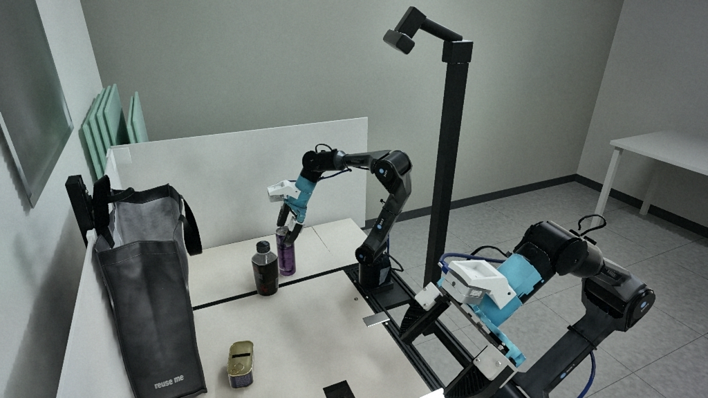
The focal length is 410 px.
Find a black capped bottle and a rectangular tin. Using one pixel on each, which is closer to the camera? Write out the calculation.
Black capped bottle: at (267, 280), depth ≈ 117.7 cm
Rectangular tin: at (239, 370), depth ≈ 91.2 cm
Compare the depths: 91.2 < 117.7
Closer to the camera: rectangular tin
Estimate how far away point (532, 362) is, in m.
2.073
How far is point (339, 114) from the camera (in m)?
2.746
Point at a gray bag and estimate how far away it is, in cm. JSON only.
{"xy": [151, 281], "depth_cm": 77.2}
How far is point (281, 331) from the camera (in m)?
1.085
